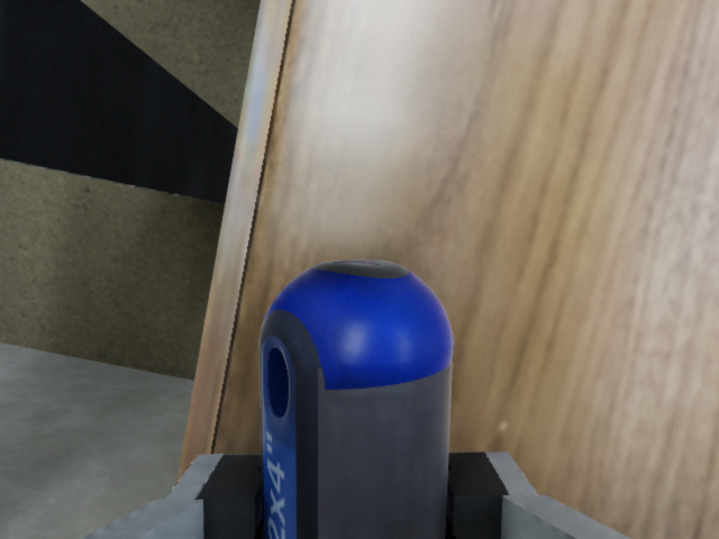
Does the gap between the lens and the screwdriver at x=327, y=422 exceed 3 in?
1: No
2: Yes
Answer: 1
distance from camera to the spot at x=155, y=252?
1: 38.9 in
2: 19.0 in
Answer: 1
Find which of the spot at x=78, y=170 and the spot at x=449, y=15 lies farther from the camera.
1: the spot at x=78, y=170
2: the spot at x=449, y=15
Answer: 1
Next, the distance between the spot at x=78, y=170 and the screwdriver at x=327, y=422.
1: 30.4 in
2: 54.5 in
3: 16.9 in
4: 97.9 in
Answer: 3
